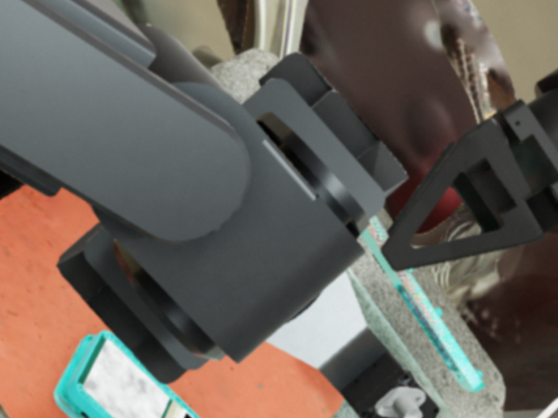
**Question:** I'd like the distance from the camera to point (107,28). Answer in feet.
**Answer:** The camera is 1.8 ft from point (107,28).

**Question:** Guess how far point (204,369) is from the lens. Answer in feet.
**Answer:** Roughly 3.3 ft.

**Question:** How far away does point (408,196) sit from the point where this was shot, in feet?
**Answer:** Roughly 6.4 ft.

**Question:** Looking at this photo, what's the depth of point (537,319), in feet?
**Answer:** About 5.5 ft.

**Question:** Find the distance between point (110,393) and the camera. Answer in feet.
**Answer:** Depth: 3.0 ft.

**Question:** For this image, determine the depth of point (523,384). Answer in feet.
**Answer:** Approximately 6.0 ft.

